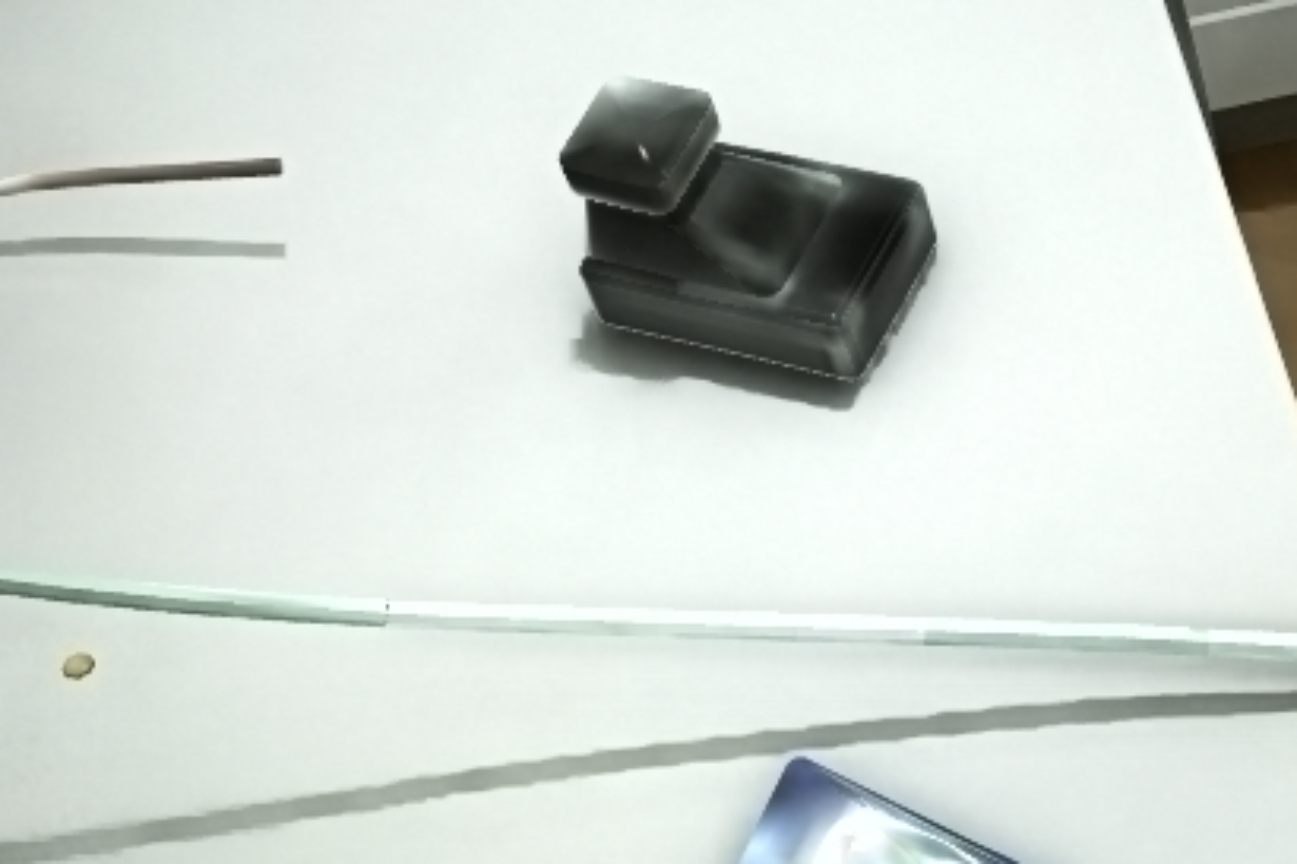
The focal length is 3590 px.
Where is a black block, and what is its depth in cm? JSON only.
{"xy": [729, 270], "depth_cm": 103.8}
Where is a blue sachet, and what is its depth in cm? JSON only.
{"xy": [852, 862], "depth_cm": 91.3}
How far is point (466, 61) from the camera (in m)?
1.17
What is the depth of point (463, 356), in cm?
107.7
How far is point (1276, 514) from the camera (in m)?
0.99
